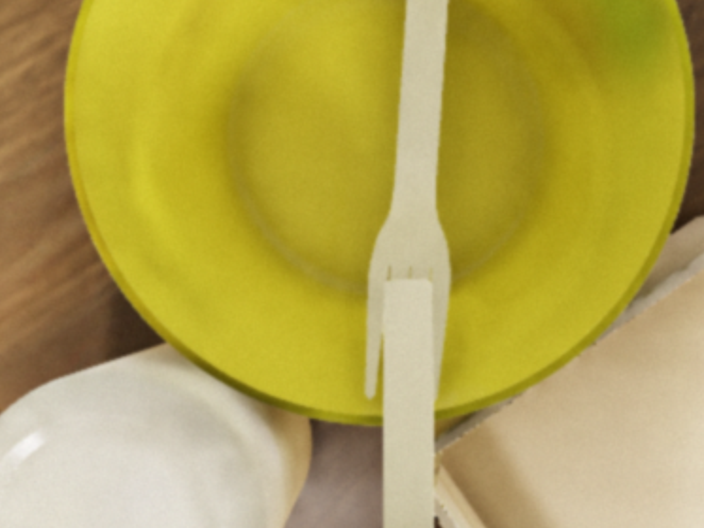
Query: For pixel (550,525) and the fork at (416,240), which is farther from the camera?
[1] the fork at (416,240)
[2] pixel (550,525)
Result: [2]
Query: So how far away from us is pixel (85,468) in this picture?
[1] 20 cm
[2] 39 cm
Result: [1]
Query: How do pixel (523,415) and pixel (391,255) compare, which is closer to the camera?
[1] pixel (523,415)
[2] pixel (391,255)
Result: [2]
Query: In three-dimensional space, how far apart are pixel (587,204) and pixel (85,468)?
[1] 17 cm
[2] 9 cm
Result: [1]
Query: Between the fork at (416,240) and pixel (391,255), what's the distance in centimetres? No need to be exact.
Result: 1 cm
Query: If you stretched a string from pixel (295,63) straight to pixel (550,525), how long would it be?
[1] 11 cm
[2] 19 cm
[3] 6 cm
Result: [2]
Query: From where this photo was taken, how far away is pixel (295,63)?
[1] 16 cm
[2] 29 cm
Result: [2]
